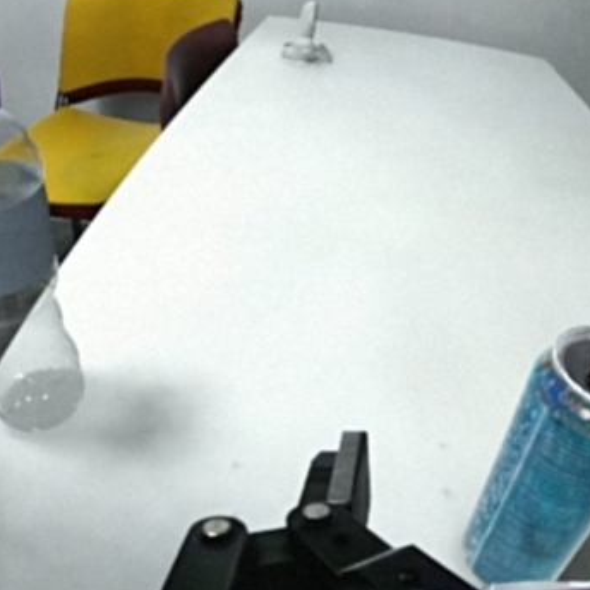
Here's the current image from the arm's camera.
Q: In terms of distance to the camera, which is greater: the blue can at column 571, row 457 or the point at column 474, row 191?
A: The point at column 474, row 191
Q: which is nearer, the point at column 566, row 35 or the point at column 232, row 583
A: The point at column 232, row 583
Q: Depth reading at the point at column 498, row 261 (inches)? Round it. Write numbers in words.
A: Twenty-four inches
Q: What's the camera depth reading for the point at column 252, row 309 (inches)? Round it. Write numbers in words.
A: Twenty-one inches
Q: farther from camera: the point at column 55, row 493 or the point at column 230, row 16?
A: The point at column 230, row 16
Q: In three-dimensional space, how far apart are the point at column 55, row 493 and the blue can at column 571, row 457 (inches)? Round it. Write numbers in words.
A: Twelve inches
